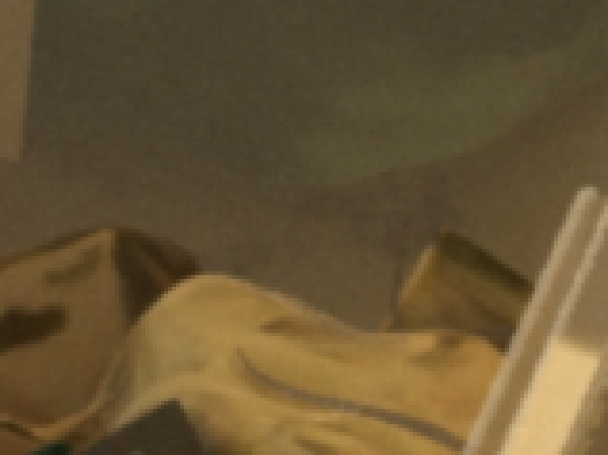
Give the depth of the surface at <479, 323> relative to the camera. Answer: Approx. 36.8 in.
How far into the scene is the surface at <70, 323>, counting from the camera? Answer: Approx. 37.1 in.
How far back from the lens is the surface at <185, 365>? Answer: Approx. 34.0 in.
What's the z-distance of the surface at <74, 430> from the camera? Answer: Approx. 34.3 in.
